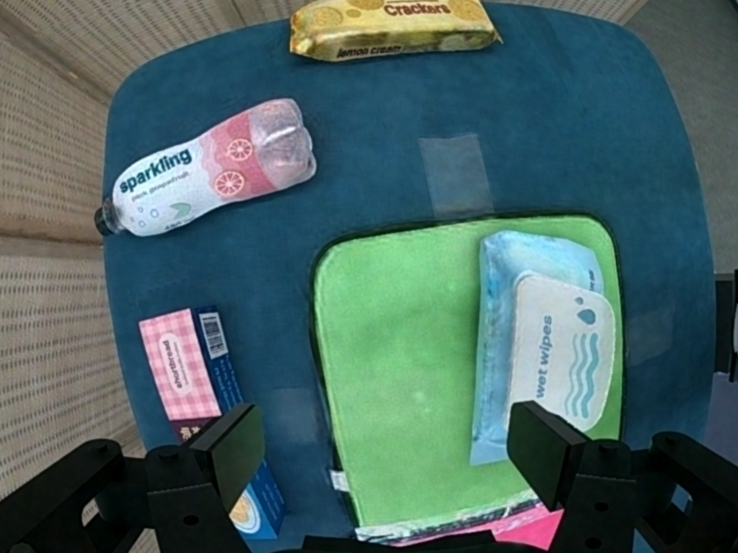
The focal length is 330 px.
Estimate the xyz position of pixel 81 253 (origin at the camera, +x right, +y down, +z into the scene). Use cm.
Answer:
(-63.5, -4.4, 53.4)

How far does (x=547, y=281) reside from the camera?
8.27 inches

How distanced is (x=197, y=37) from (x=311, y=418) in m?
0.863

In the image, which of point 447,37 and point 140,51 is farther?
point 140,51

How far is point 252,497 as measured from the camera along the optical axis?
0.218 meters

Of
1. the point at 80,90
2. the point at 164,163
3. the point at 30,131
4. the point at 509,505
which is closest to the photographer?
the point at 164,163

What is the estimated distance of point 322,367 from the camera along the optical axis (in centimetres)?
26.1

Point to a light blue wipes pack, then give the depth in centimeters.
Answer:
[532,317], 21.6 centimeters

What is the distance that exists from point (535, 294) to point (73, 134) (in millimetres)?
965

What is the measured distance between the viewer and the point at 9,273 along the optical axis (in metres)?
0.333

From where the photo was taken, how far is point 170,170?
201 mm

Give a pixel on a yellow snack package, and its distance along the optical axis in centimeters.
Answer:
[393,30], 22.6 centimeters

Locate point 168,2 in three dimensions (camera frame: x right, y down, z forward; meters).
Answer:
(-0.436, -0.580, 0.437)

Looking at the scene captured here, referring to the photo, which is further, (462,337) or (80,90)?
(80,90)

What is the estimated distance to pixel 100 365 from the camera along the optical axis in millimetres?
579

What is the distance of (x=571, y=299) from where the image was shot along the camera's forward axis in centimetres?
20.0

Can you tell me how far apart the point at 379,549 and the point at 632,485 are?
0.142 ft

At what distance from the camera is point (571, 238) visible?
0.261 meters

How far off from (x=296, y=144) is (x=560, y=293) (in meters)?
0.209
